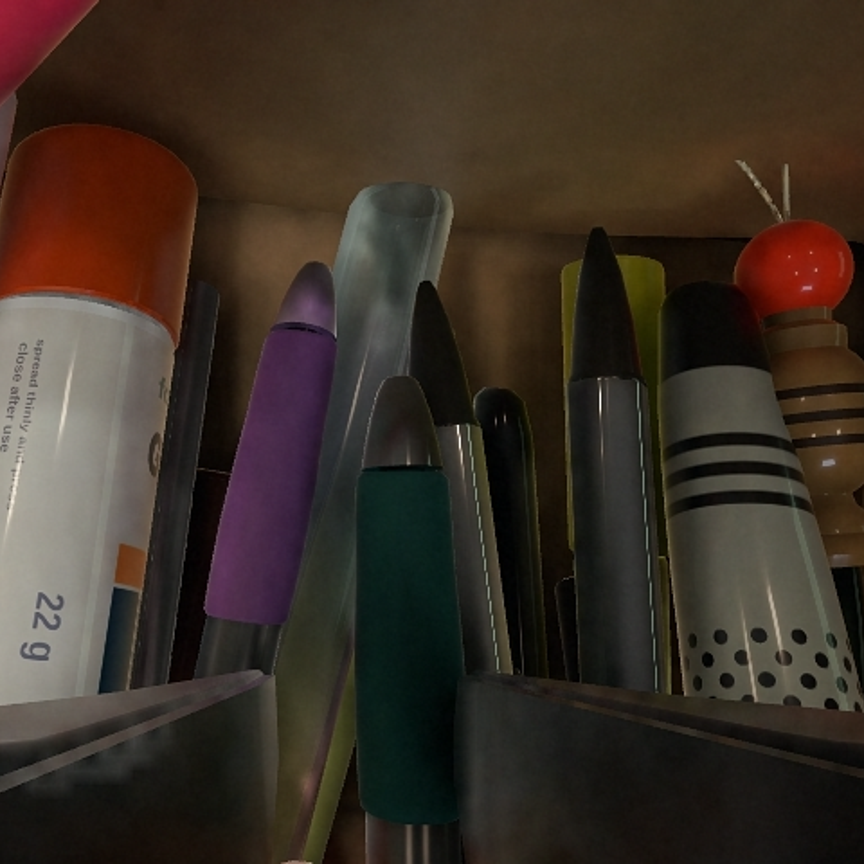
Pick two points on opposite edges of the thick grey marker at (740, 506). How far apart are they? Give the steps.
True size ≈ 1.5 cm
Endpoints: (666, 525), (807, 490)
Size in the image = sqrt((807 - 666)^2 + (525 - 490)^2) = 145 px
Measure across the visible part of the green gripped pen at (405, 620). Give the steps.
True size ≈ 1.1 cm
Endpoints: (355, 620), (460, 620)
Size in the image = 460 - 355 = 105 px
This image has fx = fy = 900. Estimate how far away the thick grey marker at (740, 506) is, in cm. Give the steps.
Depth = focal length * true size / size in the image = 900 * 1.5 / 145 = 9.3 cm
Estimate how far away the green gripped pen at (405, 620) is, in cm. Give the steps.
Depth = focal length * true size / size in the image = 900 * 1.1 / 105 = 9.4 cm
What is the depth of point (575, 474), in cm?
9.8
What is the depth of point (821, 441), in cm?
10.0
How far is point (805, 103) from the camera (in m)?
0.09
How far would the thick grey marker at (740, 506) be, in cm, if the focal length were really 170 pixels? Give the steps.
Depth = focal length * true size / size in the image = 170 * 1.5 / 145 = 1.8 cm
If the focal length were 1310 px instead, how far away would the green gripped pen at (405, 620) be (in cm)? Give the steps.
Depth = focal length * true size / size in the image = 1310 * 1.1 / 105 = 13.7 cm
